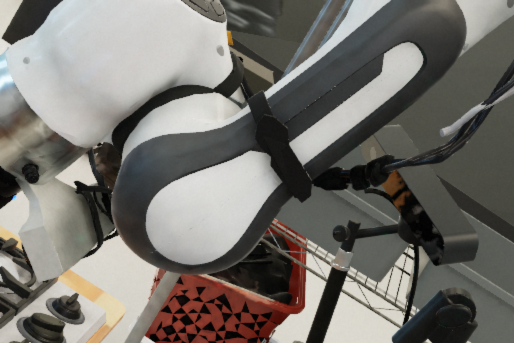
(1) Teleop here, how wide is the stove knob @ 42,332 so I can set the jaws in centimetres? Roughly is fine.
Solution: roughly 5 cm
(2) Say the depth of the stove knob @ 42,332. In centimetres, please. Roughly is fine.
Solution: roughly 129 cm
